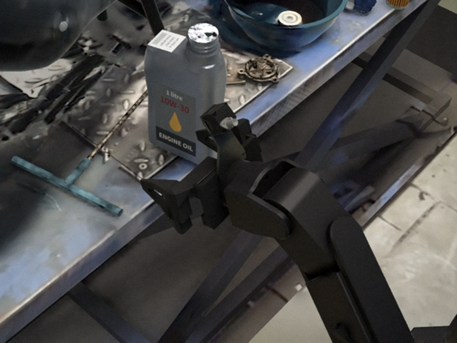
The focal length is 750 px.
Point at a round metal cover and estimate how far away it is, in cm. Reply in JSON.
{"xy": [268, 71], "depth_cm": 126.6}
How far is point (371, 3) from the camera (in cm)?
137.0
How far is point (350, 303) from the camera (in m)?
0.760
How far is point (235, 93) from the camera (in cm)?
124.0
